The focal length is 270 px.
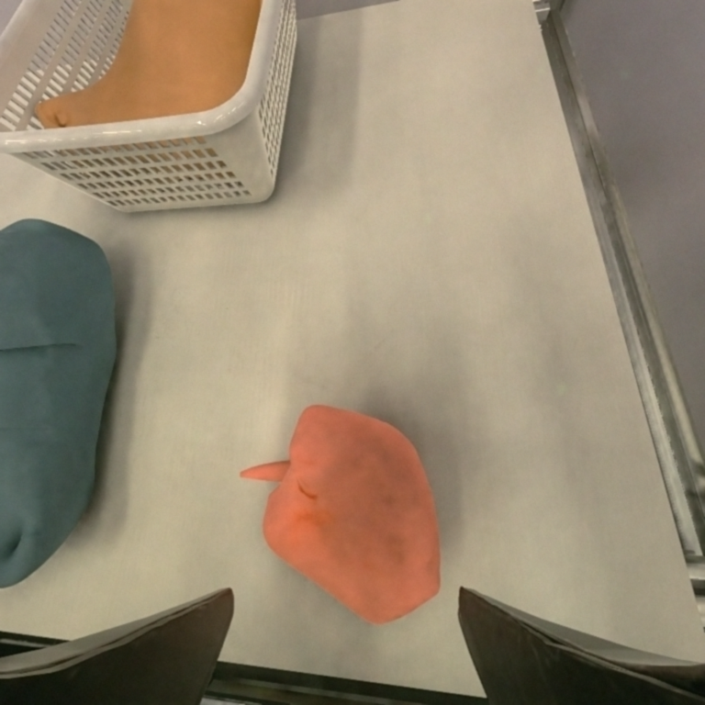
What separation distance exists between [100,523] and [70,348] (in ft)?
0.481

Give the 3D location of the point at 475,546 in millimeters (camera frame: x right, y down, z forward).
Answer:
(85, 133, 187)

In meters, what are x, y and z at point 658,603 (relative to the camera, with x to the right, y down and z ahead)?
(0.187, 0.153, 0.167)

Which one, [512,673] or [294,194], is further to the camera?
[294,194]

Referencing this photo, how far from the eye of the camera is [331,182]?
0.291m

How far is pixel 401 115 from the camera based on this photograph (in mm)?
303

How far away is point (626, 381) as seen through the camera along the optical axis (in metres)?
0.202

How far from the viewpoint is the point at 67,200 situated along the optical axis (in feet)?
1.116

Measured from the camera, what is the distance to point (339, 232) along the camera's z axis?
0.272 m

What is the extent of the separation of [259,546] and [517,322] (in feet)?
0.878

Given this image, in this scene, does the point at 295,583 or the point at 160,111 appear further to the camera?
the point at 160,111

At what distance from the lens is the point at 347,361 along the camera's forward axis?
0.235m

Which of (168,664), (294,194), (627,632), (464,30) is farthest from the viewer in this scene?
(464,30)

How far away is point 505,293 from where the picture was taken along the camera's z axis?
233 millimetres

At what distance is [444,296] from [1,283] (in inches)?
13.32

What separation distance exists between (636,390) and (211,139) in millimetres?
366

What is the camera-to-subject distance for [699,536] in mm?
204

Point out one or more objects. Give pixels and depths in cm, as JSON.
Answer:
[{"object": "white laundry basket", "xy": [258, 110], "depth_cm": 21.7}]
